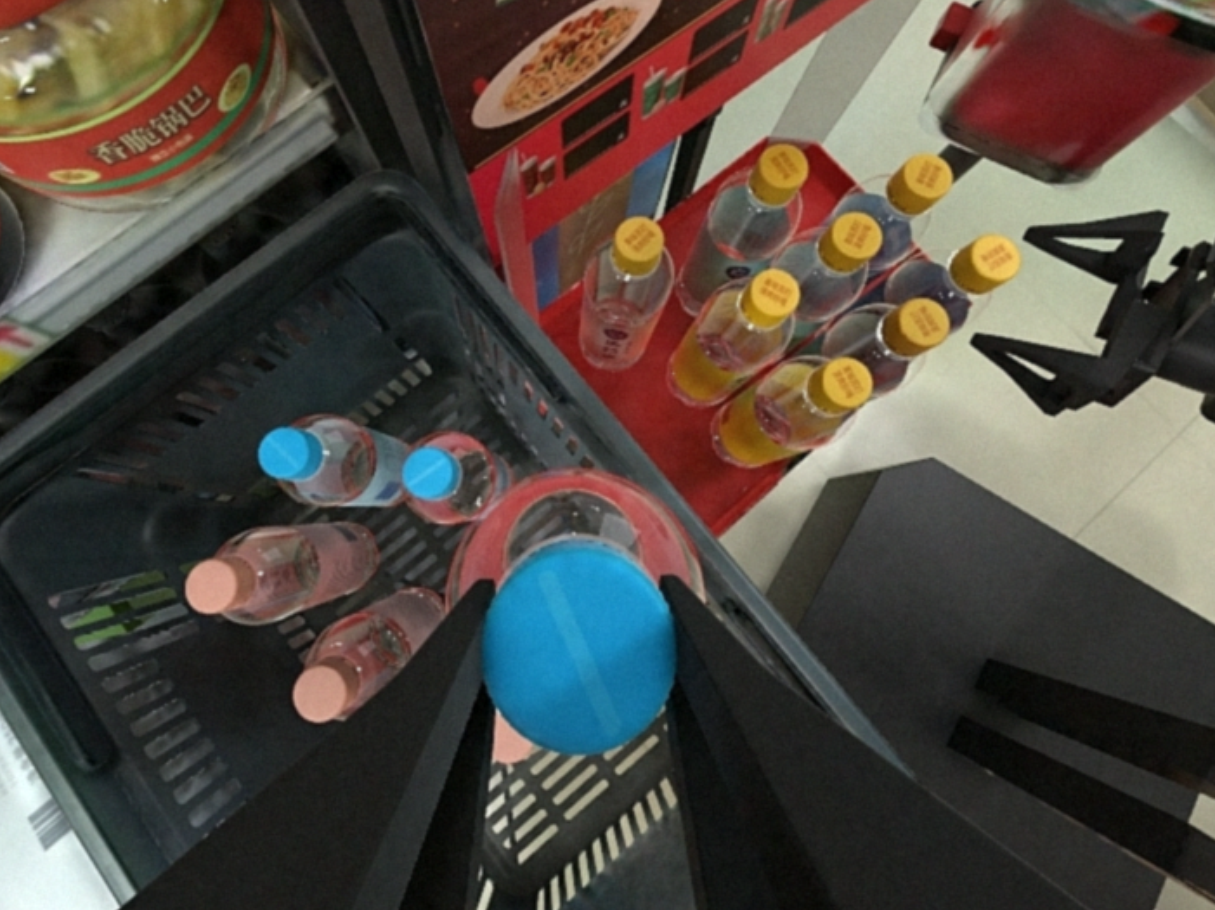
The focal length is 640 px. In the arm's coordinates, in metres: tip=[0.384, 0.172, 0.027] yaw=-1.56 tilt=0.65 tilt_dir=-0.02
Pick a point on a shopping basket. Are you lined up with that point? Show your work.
Shopping basket: at (378, 233)
Where the gripper would land if lowered vertically: (576, 598)
Error right in the image ≈ -0.106 m
Error up in the image ≈ 0.184 m
Image right, in the arm's axes = (cos(yaw), sin(yaw)) = (cos(-1.56), sin(-1.56)) = (0.011, -1.000)
Image up, in the arm's axes = (-sin(yaw), cos(yaw)) = (1.000, 0.011)
Move = error right × image right + error up × image up = -0.106 × (0.011, -1.000) + 0.184 × (1.000, 0.011) = (0.183, 0.108) m
New position = tip + move = (0.384, 0.172) + (0.183, 0.108) = (0.567, 0.280) m
Length of the move = √(0.183² + 0.108²) = 0.212 m
Lined up (within 0.02 m)? 0.212 ≥ 0.02, so no
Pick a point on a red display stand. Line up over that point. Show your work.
Red display stand: at (564, 54)
Where the gripper would land if lowered vertically: (576, 598)
Error right in the image ≈ 0.003 m
Error up in the image ≈ 0.201 m
Image right, in the arm's axes = (cos(yaw), sin(yaw)) = (cos(-1.56), sin(-1.56)) = (0.011, -1.000)
Image up, in the arm's axes = (-sin(yaw), cos(yaw)) = (1.000, 0.011)
Move = error right × image right + error up × image up = 0.003 × (0.011, -1.000) + 0.201 × (1.000, 0.011) = (0.201, -0.001) m
New position = tip + move = (0.384, 0.172) + (0.201, -0.001) = (0.585, 0.171) m
Length of the move = √(0.201² + (-0.001)²) = 0.201 m
Lined up before moving (within 0.02 m)? 0.201 ≥ 0.02, so no
